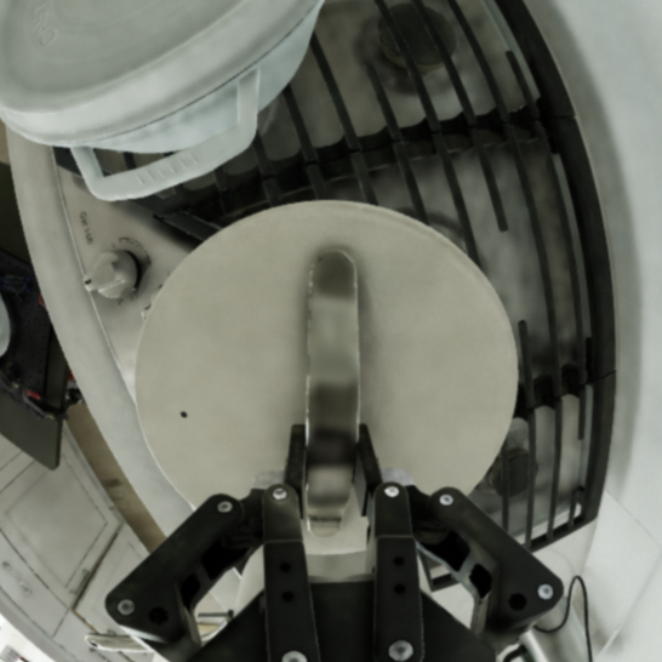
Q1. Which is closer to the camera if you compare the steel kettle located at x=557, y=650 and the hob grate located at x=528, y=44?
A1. the hob grate

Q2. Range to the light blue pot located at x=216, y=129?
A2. 202 mm

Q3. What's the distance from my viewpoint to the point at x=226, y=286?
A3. 149 mm

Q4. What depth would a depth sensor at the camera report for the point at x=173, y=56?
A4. 110 mm

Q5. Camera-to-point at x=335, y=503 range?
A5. 154 mm

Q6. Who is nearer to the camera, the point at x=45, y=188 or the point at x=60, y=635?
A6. the point at x=45, y=188

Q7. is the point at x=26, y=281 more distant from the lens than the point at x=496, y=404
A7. yes

